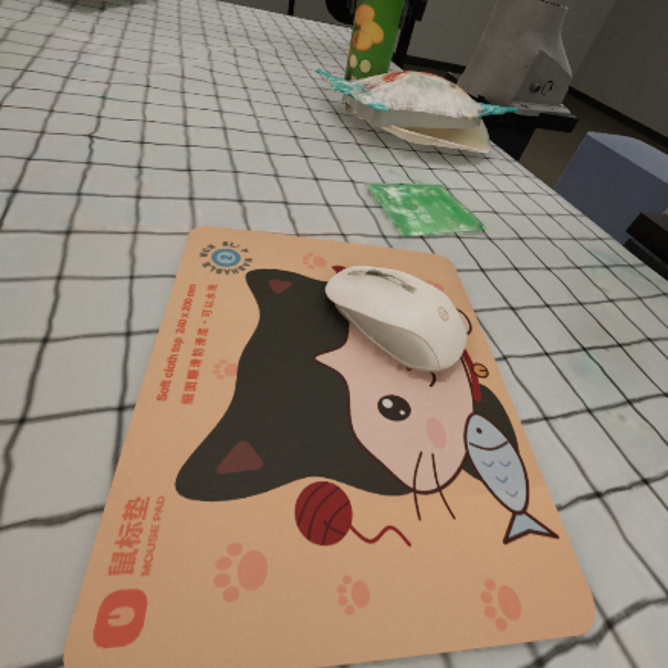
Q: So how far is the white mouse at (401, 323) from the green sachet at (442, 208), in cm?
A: ~21.2 cm
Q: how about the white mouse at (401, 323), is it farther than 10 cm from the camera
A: Yes
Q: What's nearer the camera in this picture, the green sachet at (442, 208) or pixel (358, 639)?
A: Pixel (358, 639)
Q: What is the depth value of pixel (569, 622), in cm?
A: ~15.2 cm
